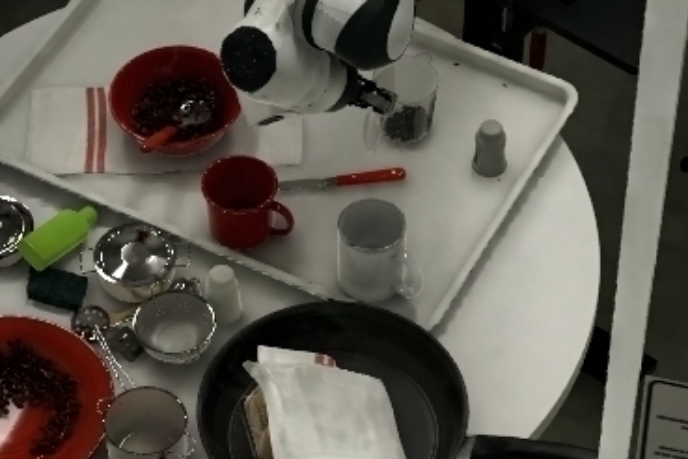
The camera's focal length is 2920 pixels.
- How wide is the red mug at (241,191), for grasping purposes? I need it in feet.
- 0.3 feet
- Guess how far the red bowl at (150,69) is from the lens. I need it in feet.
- 11.9 feet
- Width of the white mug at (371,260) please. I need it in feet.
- 0.3 feet
